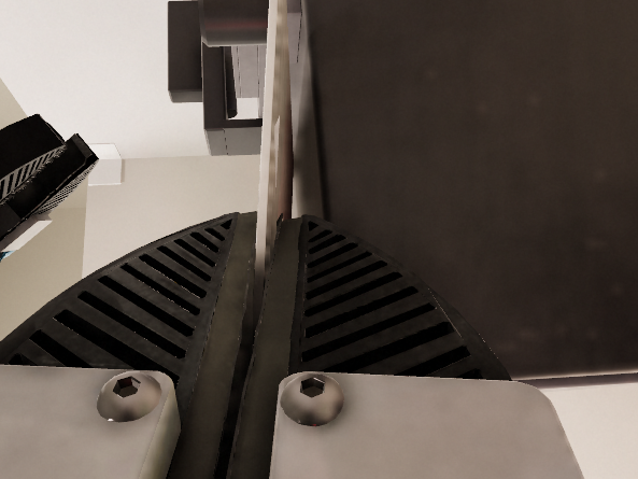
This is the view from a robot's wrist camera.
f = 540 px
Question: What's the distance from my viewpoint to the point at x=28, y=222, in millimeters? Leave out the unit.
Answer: 356

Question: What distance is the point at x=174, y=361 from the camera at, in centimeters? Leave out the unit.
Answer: 7.7

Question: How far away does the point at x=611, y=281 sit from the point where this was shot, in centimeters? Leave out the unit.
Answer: 16.0

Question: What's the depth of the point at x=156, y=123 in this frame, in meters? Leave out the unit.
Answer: 0.748

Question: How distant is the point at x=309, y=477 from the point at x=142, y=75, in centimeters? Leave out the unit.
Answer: 67.9

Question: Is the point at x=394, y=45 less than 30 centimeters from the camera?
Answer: yes

